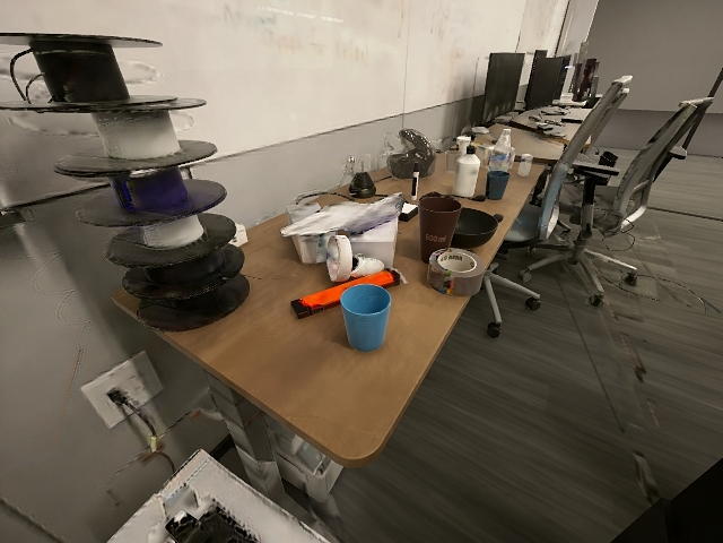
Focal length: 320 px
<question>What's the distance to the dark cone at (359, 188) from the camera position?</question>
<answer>1063 millimeters.</answer>
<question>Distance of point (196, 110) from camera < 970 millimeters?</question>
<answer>Yes.</answer>
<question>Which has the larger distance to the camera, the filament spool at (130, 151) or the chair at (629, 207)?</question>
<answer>The chair.</answer>
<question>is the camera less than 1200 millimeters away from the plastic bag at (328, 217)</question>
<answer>Yes.</answer>
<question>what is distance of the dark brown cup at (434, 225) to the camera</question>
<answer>651 millimeters.</answer>
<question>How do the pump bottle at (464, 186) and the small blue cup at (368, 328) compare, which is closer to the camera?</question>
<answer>The small blue cup.</answer>
